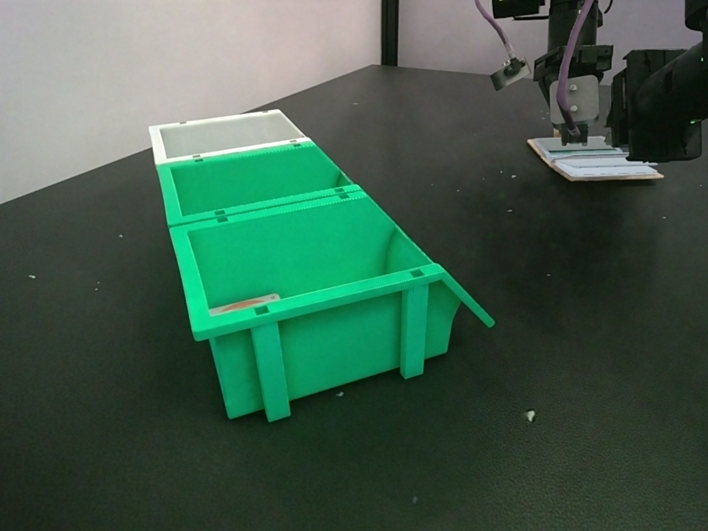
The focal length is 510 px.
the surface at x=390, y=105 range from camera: 87.2 cm
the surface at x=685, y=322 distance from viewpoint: 36.8 cm
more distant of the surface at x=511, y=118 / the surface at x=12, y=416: the surface at x=511, y=118
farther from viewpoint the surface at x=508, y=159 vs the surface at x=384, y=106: the surface at x=384, y=106
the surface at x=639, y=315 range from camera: 37.6 cm
